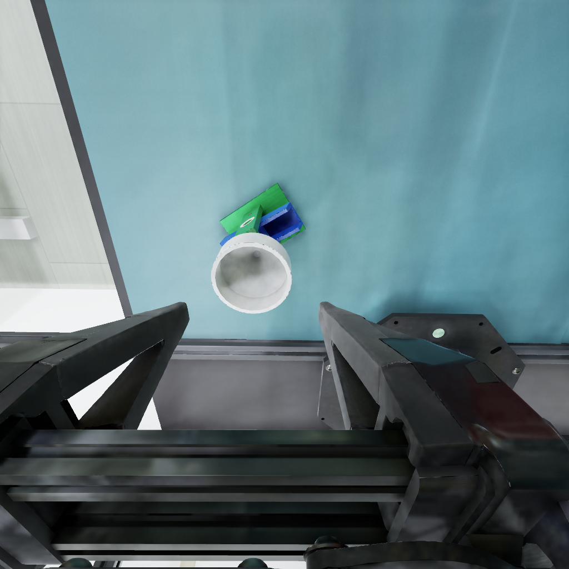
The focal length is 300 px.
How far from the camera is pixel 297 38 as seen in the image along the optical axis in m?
0.201

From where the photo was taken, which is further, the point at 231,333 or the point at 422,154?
the point at 231,333

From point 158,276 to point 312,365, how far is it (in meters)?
0.198

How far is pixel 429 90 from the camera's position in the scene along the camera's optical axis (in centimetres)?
21.5

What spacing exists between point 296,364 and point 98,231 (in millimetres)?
987

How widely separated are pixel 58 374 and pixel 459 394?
93mm

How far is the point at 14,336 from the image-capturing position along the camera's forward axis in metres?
0.322

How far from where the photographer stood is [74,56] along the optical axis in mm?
206

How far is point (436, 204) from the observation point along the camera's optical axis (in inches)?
10.01

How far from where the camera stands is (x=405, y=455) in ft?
0.214

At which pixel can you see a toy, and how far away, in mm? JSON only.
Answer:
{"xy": [264, 226], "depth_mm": 240}

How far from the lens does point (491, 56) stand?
20.6 cm

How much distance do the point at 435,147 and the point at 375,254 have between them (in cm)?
9.7

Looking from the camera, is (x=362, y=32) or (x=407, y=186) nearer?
(x=362, y=32)

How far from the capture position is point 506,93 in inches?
8.50

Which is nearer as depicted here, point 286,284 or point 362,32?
point 286,284

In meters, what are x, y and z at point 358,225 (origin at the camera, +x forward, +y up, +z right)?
(0.263, 0.052, 0.065)

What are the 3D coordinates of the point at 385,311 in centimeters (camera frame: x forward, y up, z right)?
(30.7, -2.8, 10.5)
